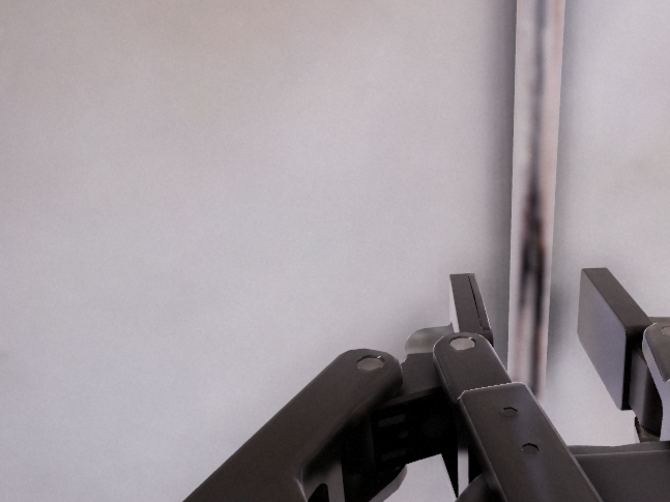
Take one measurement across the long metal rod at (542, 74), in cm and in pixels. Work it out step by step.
Real size ≈ 1.1 cm
Edges: (514, 74), (561, 75)
Size in pixels = sqrt((561 - 514)^2 + (75 - 74)^2) = 47 px
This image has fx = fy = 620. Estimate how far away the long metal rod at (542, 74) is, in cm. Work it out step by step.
Depth = focal length * real size / size in pixels = 620 * 1.1 / 47 = 14.5 cm
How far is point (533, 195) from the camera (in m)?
0.158
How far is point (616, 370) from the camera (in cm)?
14.1
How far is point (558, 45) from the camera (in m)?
0.146
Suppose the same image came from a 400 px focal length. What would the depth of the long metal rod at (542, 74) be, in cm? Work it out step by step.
Depth = focal length * real size / size in pixels = 400 * 1.1 / 47 = 9.4 cm
